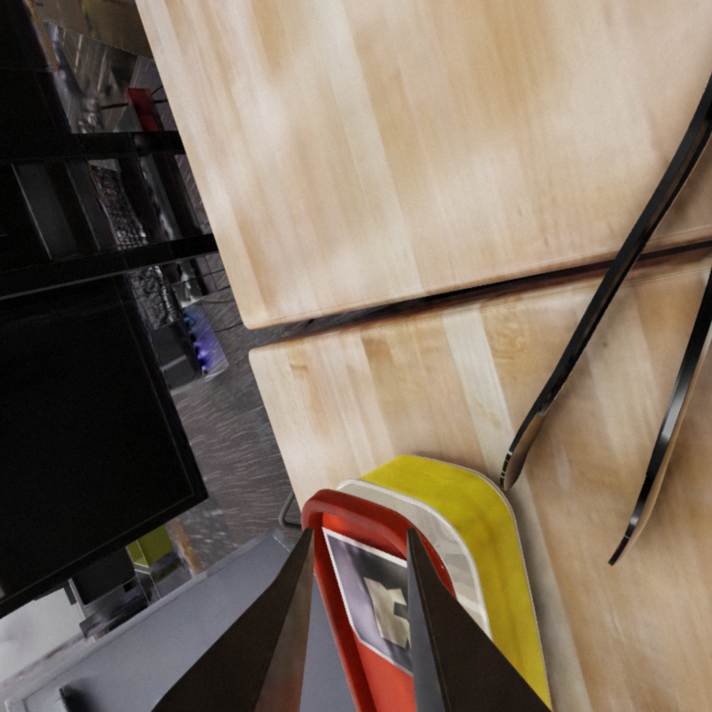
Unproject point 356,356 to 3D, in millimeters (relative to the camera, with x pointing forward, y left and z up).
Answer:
(350, -1, 1)

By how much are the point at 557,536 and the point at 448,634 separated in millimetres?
184

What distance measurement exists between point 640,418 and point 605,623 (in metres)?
0.130

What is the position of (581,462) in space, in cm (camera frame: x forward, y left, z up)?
(24.3, -11.5, -5.4)

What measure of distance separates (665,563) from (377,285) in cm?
21.3

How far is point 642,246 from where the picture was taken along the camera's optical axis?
0.175 meters

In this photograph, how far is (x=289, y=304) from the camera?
39.3 cm

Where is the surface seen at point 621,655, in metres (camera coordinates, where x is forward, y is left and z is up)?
(0.266, -0.145, -0.163)

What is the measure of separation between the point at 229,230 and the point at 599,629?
0.391 m

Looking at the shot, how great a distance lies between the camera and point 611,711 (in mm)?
285

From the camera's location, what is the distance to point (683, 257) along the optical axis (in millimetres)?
196

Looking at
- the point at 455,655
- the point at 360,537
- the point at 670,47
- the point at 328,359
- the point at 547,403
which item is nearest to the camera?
the point at 455,655

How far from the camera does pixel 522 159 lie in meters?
0.212

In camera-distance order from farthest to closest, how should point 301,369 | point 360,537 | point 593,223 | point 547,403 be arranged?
point 301,369 → point 360,537 → point 547,403 → point 593,223

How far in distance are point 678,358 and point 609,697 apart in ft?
0.708

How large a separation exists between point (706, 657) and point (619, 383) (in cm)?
13.9

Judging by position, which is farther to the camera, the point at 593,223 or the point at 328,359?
the point at 328,359

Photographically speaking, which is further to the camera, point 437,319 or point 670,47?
point 437,319

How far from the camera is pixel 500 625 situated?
0.854 feet

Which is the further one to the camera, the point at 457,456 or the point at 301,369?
the point at 301,369

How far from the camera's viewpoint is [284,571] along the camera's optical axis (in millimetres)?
140

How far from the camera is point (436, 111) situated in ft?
0.773

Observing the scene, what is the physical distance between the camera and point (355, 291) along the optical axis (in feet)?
1.074
